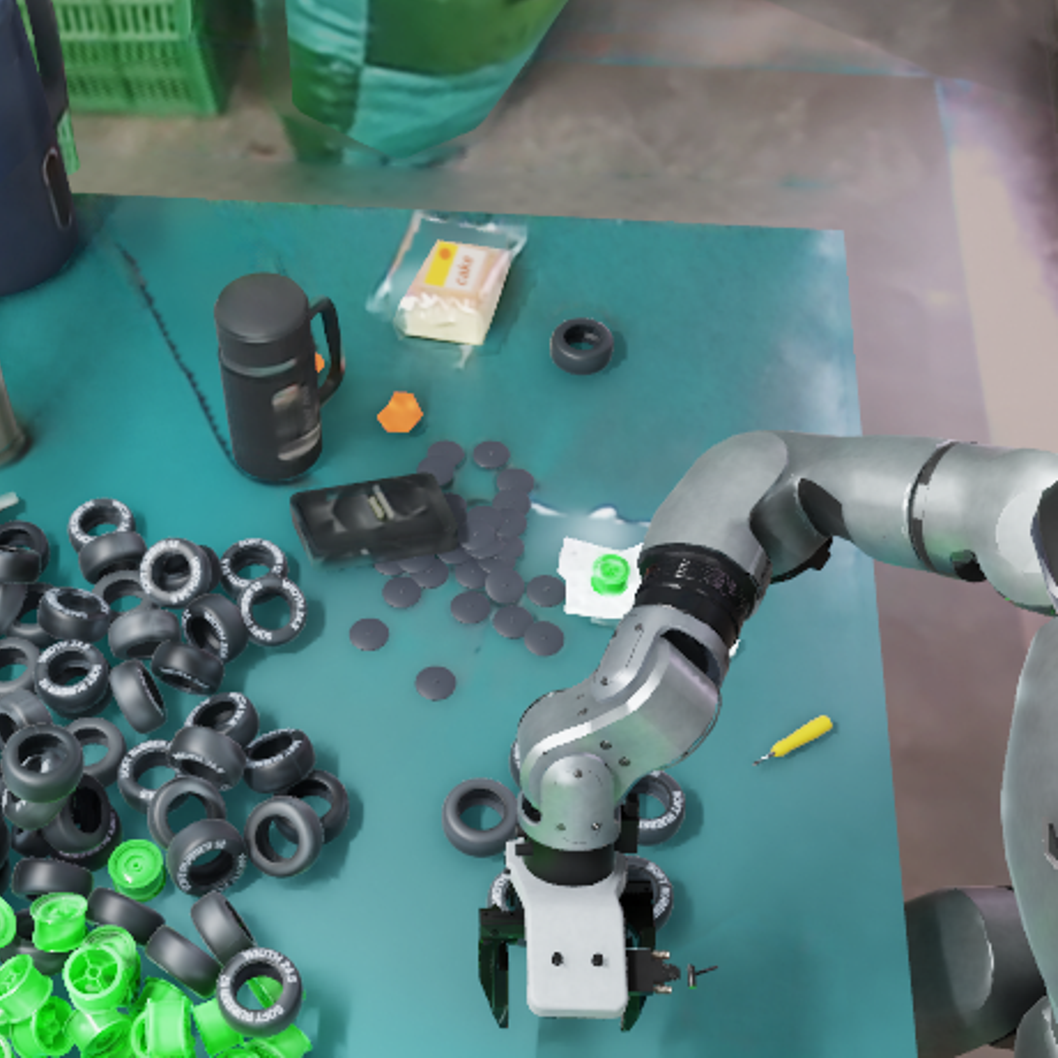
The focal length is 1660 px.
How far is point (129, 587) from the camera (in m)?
1.202
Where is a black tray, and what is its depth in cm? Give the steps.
Pixel: (359, 532)
Opposite edges: (296, 534), (450, 509)
Size in pixels = sqrt((450 - 296)**2 + (534 - 509)**2) = 156 px
Real size ~ 11.3 cm
Distance from the camera = focal length * real size / size in pixels = 1660 * 11.3 / 156 = 120.2 cm
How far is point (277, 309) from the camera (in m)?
1.163
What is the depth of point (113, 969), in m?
0.943
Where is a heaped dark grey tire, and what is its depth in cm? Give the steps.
Pixel: (279, 1010)
Opposite edges: (259, 947), (259, 1039)
Size in pixels = 1039 - 947 = 92 px
Real size ~ 5.1 cm
Distance from the camera = focal length * real size / size in pixels = 1660 * 5.1 / 92 = 92.0 cm
